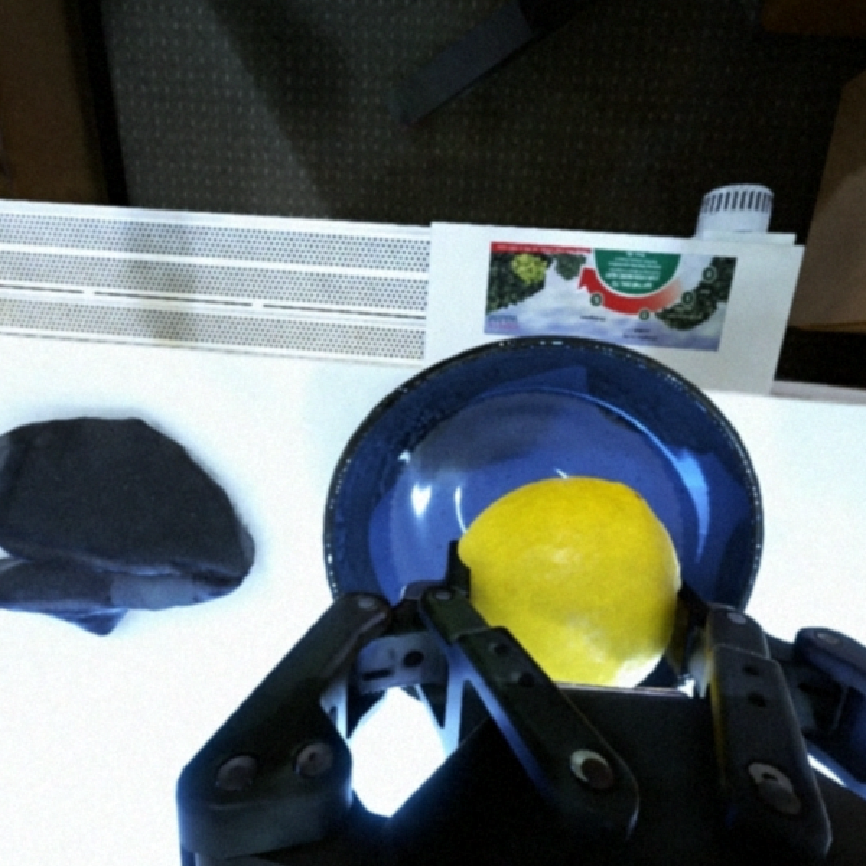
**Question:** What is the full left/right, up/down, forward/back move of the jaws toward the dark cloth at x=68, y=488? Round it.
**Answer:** Left: 25 cm, up: 0 cm, forward: 8 cm

